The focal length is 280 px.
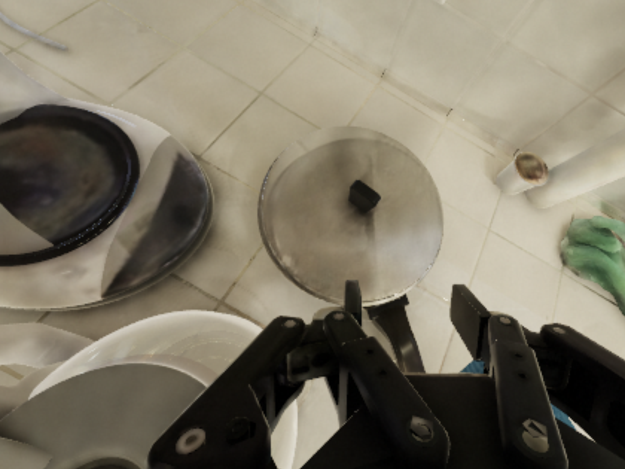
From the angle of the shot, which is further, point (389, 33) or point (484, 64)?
point (389, 33)

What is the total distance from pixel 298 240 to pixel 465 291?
0.14 m

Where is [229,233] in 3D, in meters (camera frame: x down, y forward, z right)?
(-0.004, 0.315, -0.076)

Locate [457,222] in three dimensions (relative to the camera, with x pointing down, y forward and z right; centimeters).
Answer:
(-1.6, 32.4, 18.6)

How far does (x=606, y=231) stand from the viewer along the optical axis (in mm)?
309

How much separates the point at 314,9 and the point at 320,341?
1.397ft

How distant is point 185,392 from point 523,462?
133mm

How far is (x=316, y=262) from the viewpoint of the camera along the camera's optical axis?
0.24 m

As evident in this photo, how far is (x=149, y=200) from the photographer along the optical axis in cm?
26.8

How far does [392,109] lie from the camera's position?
364mm

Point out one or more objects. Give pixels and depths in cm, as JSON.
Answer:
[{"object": "small whitish container", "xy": [523, 170], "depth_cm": 29.5}, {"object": "green cloth", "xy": [597, 240], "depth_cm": 29.3}, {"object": "silver pot", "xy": [401, 340], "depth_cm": 23.2}]

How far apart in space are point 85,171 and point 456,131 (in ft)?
1.33

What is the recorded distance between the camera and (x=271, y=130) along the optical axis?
0.35 metres

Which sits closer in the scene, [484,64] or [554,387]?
[554,387]

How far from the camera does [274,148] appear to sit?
34.2 cm

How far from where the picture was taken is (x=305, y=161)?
0.26 meters

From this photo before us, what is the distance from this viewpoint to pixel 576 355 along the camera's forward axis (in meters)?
0.09

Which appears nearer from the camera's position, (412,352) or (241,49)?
(412,352)
